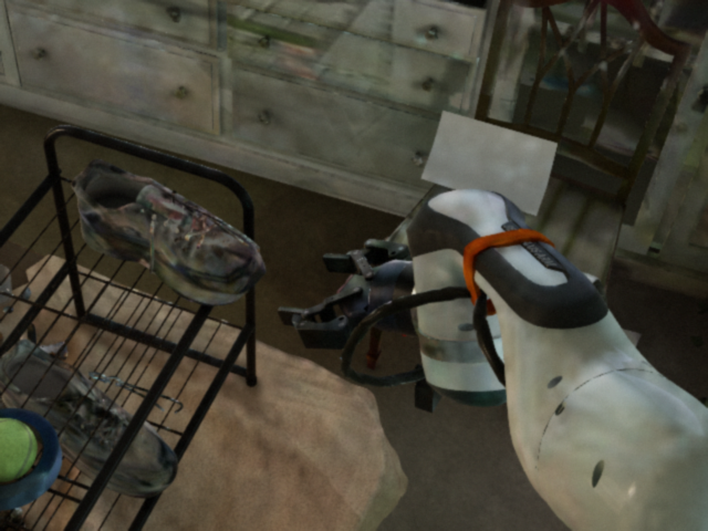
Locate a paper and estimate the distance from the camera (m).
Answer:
(464, 143), 2.409 m

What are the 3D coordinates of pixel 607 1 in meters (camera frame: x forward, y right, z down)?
(2.117, 0.530, -0.551)

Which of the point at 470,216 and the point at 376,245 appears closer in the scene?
the point at 470,216

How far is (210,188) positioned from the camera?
2923mm

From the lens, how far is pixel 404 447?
2.381 metres

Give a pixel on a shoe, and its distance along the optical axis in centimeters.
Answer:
(219, 269), 118.9 centimeters

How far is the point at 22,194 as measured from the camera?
9.341 feet

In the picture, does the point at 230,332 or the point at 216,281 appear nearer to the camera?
the point at 216,281

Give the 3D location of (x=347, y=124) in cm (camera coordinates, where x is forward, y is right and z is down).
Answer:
(274.7, -1.6, -38.2)

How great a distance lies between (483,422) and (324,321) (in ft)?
4.814

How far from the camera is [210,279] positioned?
3.901 ft

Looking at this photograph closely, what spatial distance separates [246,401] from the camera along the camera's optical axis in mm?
1504

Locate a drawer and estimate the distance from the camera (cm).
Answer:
[95, 61], 287.1 cm

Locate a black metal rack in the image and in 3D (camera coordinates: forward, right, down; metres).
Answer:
(154,396), at (1.130, -0.222, 0.146)

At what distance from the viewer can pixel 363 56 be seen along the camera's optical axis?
2550 mm

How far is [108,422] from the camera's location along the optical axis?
1.228 m

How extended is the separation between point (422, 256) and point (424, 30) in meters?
1.614

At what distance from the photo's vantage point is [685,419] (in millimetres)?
555

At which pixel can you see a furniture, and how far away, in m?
(563, 221), 2.280 m

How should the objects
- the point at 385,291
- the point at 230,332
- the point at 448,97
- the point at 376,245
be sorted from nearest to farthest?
the point at 385,291 → the point at 376,245 → the point at 230,332 → the point at 448,97

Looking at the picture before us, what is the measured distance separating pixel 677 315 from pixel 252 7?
138.0 cm

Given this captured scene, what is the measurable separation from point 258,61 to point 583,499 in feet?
7.339
